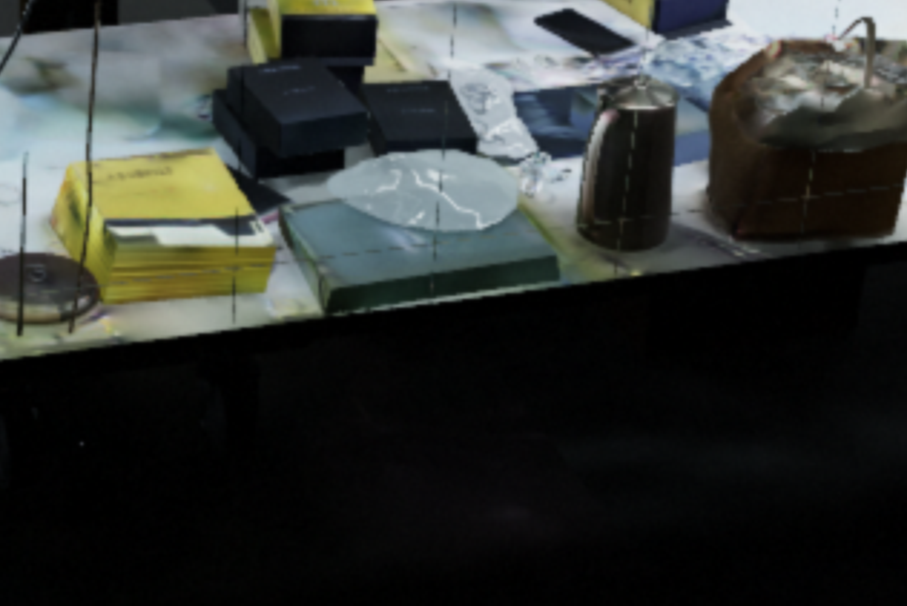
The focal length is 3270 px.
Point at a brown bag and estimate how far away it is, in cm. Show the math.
Location: (762, 113)
Opposite edges: (823, 37), (834, 240)
Span in the image = sqrt((834 - 823)^2 + (240 - 37)^2) = 203 px
True span: about 26.2 cm
Distance = focal length * true span / span in the image = 3270 * 26.2 / 203 = 422.0 cm
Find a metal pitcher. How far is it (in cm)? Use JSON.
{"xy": [621, 99], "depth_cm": 400.9}
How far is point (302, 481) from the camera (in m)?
4.936
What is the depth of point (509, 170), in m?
4.262
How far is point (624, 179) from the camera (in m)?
4.040
